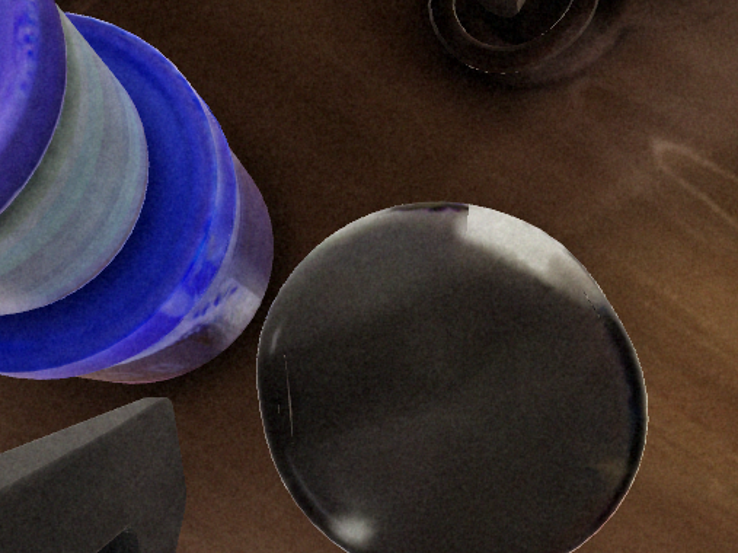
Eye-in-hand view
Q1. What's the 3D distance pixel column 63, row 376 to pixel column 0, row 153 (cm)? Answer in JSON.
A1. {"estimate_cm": 7.0}

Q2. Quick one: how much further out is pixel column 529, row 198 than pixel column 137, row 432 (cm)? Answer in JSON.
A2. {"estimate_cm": 14.7}

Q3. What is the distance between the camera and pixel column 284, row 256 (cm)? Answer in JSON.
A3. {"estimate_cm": 22.7}

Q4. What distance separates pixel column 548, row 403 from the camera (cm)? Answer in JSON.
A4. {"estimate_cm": 8.8}

